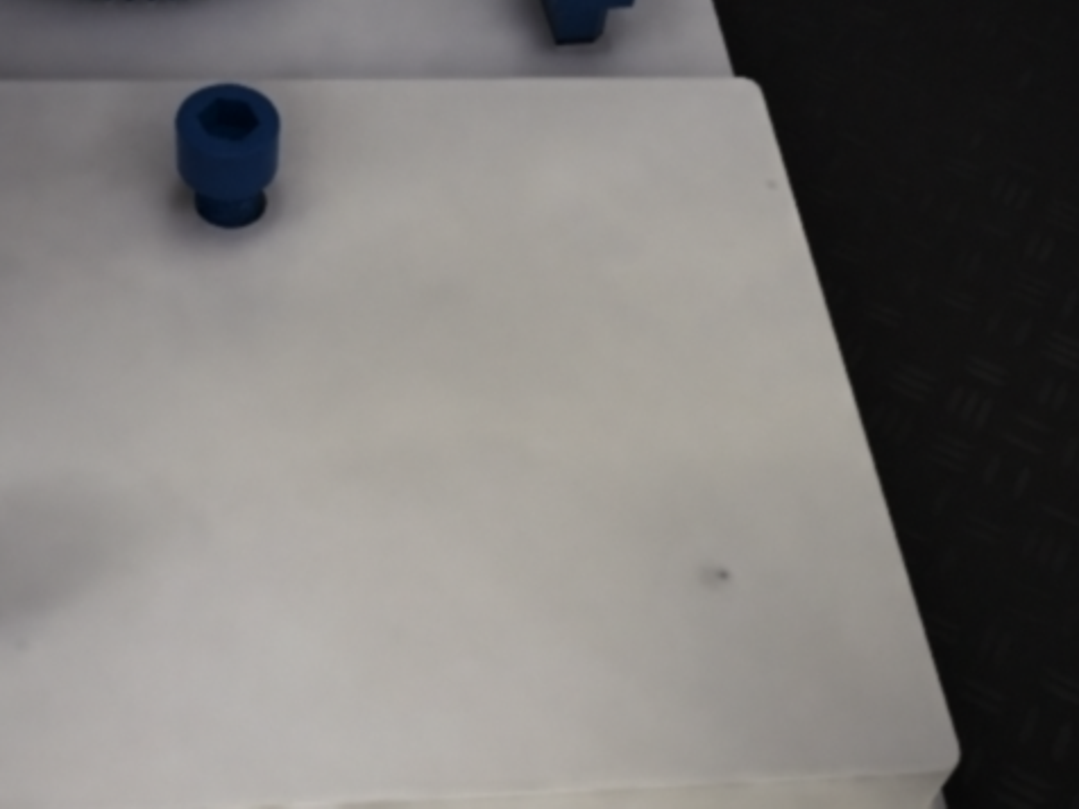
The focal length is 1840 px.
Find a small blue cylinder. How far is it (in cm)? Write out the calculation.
Pixel: (214, 157)
Endpoints: (227, 83), (227, 228)
Size in pixels = 228 - 83 = 145 px
Actual size ≈ 1.9 cm
Depth = focal length × actual size / size in pixels = 1840 × 1.9 / 145 = 24.1 cm
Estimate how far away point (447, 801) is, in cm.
18.8
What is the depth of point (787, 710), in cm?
19.7
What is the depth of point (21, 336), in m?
0.22
